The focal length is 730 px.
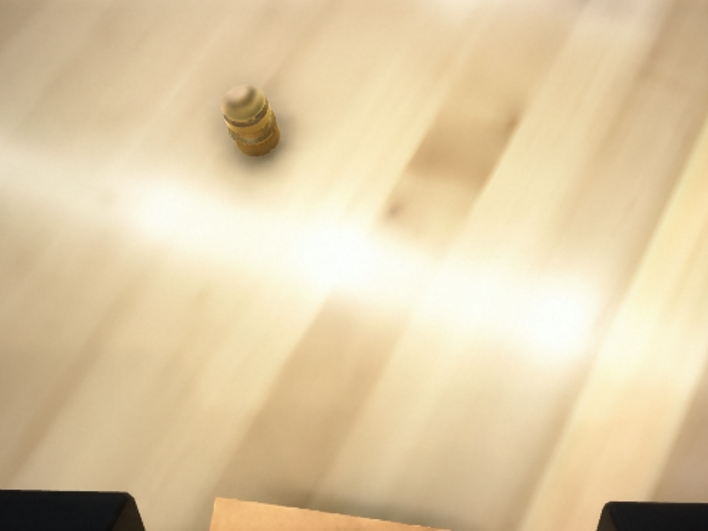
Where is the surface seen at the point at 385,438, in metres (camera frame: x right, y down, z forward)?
(0.009, 0.048, 0.203)

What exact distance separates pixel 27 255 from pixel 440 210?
13.4 centimetres

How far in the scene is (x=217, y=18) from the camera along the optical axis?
0.876 ft

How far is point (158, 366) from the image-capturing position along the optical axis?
0.218m

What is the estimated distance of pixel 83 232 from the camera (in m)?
0.239

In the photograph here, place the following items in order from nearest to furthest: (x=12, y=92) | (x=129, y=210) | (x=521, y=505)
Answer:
(x=521, y=505) < (x=129, y=210) < (x=12, y=92)

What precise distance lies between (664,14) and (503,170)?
8.2 centimetres

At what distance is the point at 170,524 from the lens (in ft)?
0.658

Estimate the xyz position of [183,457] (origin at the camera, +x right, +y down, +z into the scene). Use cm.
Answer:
(-4.8, 5.5, 20.7)

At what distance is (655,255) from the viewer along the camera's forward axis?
21.5cm

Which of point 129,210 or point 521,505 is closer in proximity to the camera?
point 521,505

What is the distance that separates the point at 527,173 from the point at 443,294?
0.049m

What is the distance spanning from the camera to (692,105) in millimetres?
233

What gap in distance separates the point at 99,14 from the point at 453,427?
199 mm

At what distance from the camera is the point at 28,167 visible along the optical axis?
0.251 m

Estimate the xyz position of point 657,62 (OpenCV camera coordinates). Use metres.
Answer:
(0.101, -0.067, 0.240)

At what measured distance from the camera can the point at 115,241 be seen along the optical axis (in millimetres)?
236

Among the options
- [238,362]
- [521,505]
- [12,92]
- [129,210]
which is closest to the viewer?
[521,505]

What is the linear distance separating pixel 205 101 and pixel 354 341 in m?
0.102

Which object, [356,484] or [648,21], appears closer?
[356,484]

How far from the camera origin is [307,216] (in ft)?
0.762

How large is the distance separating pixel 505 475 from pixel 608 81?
13.2cm
